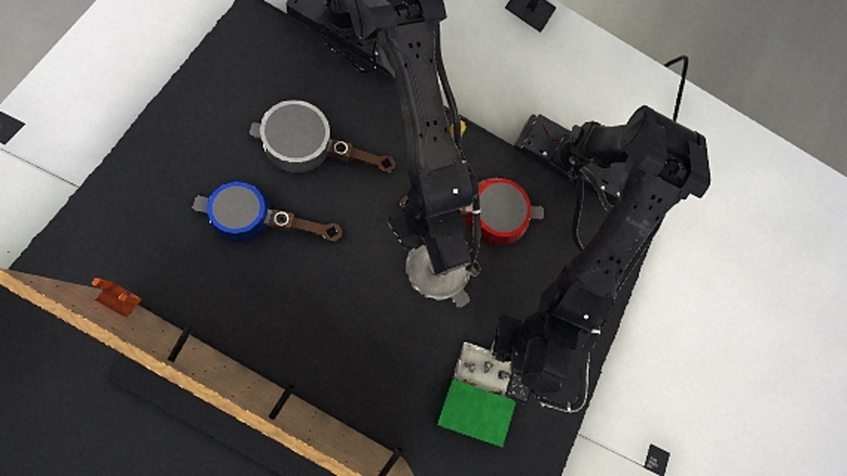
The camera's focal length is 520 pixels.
[request] Any idea how wide the milk pan at 229,216 is? Measure in centimetres.
[reply] Somewhere near 10.7 centimetres.
[request] Please report the distance between the lens and the handle at 348,155. Measure in centimetres.
[reply] The depth is 97.1 centimetres.
[request] At what distance from the camera does the milk pan at 229,216 appear? Measure in centimetres.
[reply] The camera is 87.7 centimetres from the milk pan at 229,216.
[request] In this image, is the saucepan at 287,137 narrower than 20 centimetres? Answer yes or no.
[reply] Yes.
